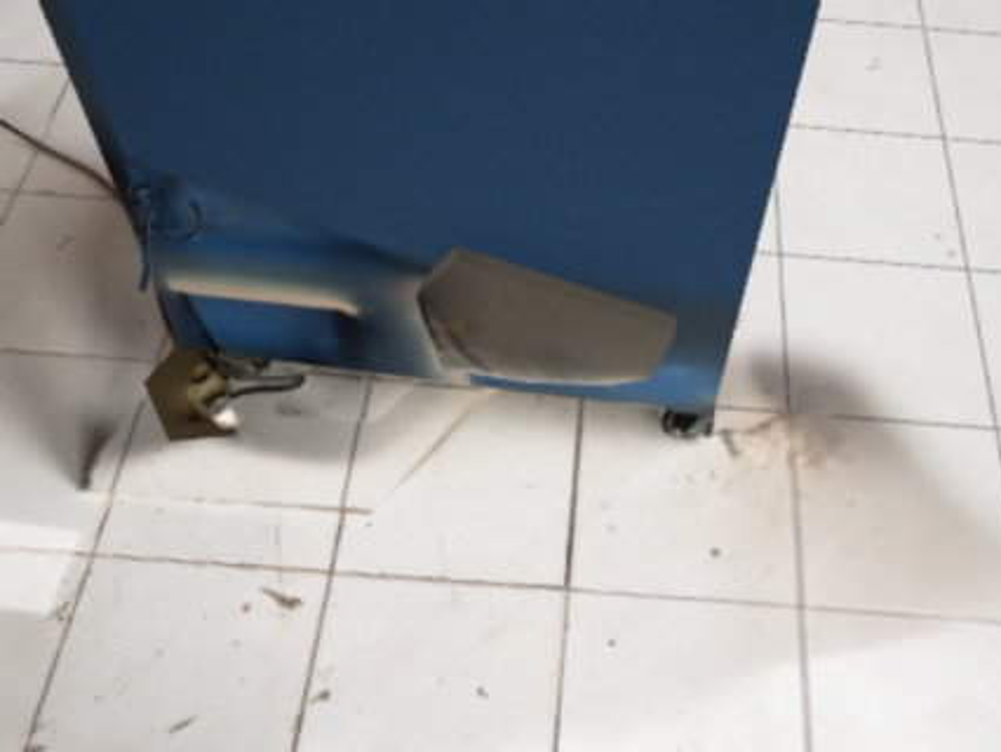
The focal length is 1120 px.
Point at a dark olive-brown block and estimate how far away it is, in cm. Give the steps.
Pixel: (179, 377)
Edge pixels: (157, 411), (230, 379)
Size in pixels = sqrt((230 - 157)**2 + (411 - 379)**2) = 80 px
Real size ~ 10.2 cm
Distance from the camera = focal length * real size / size in pixels = 1120 * 10.2 / 80 = 142.8 cm
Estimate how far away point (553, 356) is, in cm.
135.7
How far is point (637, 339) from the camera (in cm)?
132.2
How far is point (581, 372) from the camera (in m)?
1.381
